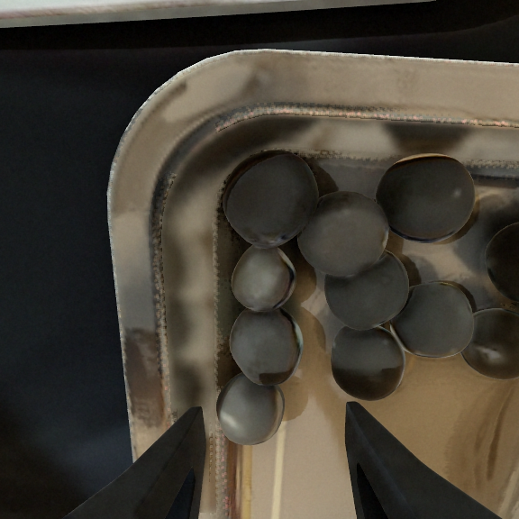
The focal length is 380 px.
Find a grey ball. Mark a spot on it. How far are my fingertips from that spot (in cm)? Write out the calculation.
Where the fingertips would meet: at (274, 422), depth ≈ 10.4 cm
Grey ball: at (260, 413), depth ≈ 14.0 cm
Ahead = object depth - fingertip depth = 14.0 - 10.4 = 3.6 cm
Right of the fingertips ≈ -0.5 cm
Down from the fingertips ≈ 1.2 cm
Total distance = sqrt(ahead^2 + right^2 + down^2) = sqrt(3.6^2 + (-0.5)^2 + 1.2^2) = 3.8 cm
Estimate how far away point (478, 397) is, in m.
0.171
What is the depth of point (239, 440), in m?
0.143
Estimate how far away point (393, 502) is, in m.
0.065
